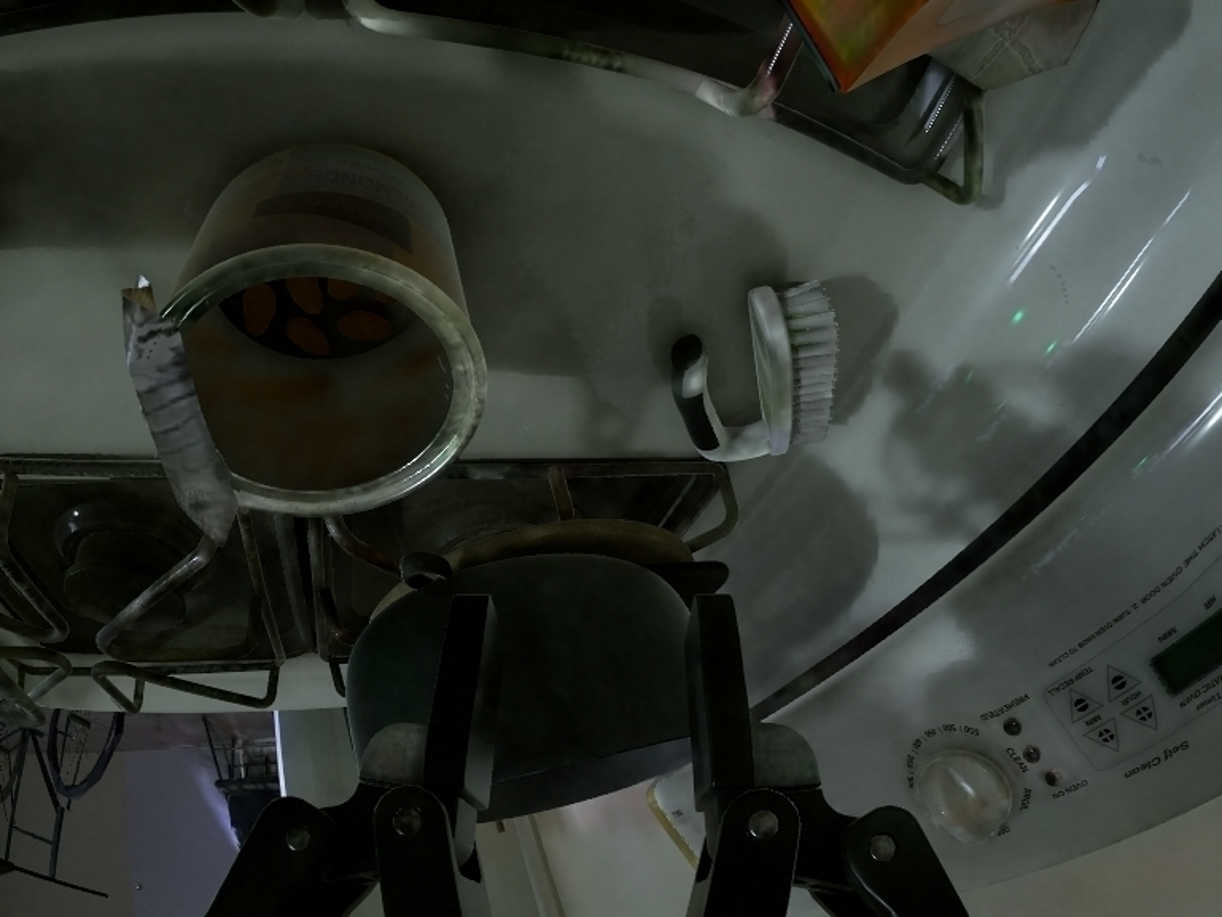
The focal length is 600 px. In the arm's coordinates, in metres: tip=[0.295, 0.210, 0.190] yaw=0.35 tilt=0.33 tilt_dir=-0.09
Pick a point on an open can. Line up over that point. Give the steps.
Open can: pixel (320, 446)
Where the gripper would land: (486, 268)
Offset right in the picture ~ -0.062 m
Offset up in the picture ~ -0.019 m
Picture right, in the arm's axes = (cos(yaw), sin(yaw)) = (cos(0.35), sin(0.35)) = (0.939, 0.343)
Picture up, in the arm's axes = (-sin(yaw), cos(yaw)) = (-0.343, 0.939)
Move = offset right * picture right + offset up * picture up = -0.062 * (0.939, 0.343) + (-0.019) * (-0.343, 0.939) = (-0.052, -0.039) m
Target = tip + move = (0.295, 0.210) + (-0.052, -0.039) = (0.243, 0.171) m
Length of the move = sqrt((-0.052)**2 + (-0.039)**2) = 0.065 m
Lined up already (within 0.02 m)? 0.065 >= 0.02, so no
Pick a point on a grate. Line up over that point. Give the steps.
Grate: pixel (171, 578)
Where the gripper would land: (486, 268)
Offset right in the picture ~ -0.157 m
Offset up in the picture ~ -0.074 m
Picture right, in the arm's axes = (cos(yaw), sin(yaw)) = (cos(0.35), sin(0.35)) = (0.939, 0.343)
Picture up, in the arm's axes = (-sin(yaw), cos(yaw)) = (-0.343, 0.939)
Move = offset right * picture right + offset up * picture up = -0.157 * (0.939, 0.343) + (-0.074) * (-0.343, 0.939) = (-0.122, -0.123) m
Target = tip + move = (0.295, 0.210) + (-0.122, -0.123) = (0.173, 0.087) m
Length of the move = sqrt((-0.122)**2 + (-0.123)**2) = 0.173 m
Lined up already (within 0.02 m)? 0.173 >= 0.02, so no
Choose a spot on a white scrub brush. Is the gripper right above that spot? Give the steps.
White scrub brush: pixel (799, 331)
Where the gripper would land: (486, 268)
Offset right in the picture ~ 0.110 m
Offset up in the picture ~ -0.032 m
Picture right, in the arm's axes = (cos(yaw), sin(yaw)) = (cos(0.35), sin(0.35)) = (0.939, 0.343)
Picture up, in the arm's axes = (-sin(yaw), cos(yaw)) = (-0.343, 0.939)
Move = offset right * picture right + offset up * picture up = 0.110 * (0.939, 0.343) + (-0.032) * (-0.343, 0.939) = (0.114, 0.008) m
Target = tip + move = (0.295, 0.210) + (0.114, 0.008) = (0.409, 0.218) m
Length of the move = sqrt(0.114**2 + 0.008**2) = 0.114 m
Lined up (within 0.02 m)? 0.114 >= 0.02, so no
